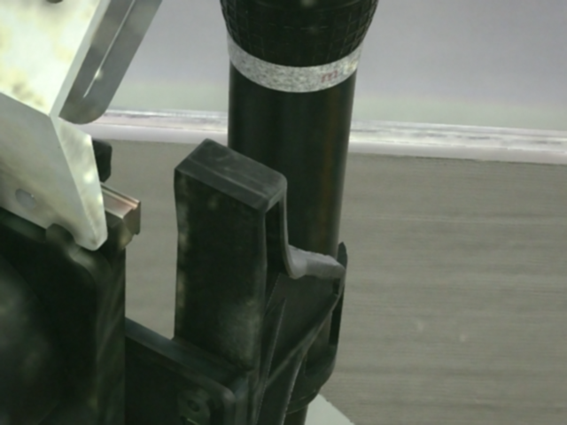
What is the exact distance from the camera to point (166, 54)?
3.560 feet

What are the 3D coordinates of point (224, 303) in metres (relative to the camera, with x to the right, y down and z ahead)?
(-0.013, 0.020, 0.459)

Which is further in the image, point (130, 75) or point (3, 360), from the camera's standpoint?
point (130, 75)

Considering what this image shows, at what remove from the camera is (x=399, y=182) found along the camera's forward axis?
106.3 cm

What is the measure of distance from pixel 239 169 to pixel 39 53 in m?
0.060

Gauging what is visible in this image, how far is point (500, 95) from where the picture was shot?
3.597 feet

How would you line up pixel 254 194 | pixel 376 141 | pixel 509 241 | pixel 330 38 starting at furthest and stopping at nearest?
1. pixel 376 141
2. pixel 509 241
3. pixel 330 38
4. pixel 254 194

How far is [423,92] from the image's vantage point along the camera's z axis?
43.23 inches

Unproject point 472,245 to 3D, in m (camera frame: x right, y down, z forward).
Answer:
(0.092, 0.016, 1.040)

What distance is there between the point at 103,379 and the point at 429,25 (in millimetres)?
620

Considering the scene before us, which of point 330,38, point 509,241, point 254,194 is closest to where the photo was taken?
point 254,194

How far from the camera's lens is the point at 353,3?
53.8cm

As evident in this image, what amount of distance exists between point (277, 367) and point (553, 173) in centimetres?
55.6

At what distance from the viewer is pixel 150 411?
488 mm

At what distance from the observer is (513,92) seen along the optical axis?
1094mm

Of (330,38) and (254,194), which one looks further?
(330,38)

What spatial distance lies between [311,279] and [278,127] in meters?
0.051

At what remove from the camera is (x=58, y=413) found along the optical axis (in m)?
0.474

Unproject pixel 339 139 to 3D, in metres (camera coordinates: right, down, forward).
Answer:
(0.015, -0.020, 0.579)

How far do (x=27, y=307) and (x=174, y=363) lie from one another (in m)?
0.038

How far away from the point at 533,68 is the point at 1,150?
685 millimetres

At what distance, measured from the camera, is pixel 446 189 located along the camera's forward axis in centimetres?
106.1

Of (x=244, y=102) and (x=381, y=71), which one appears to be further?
(x=381, y=71)
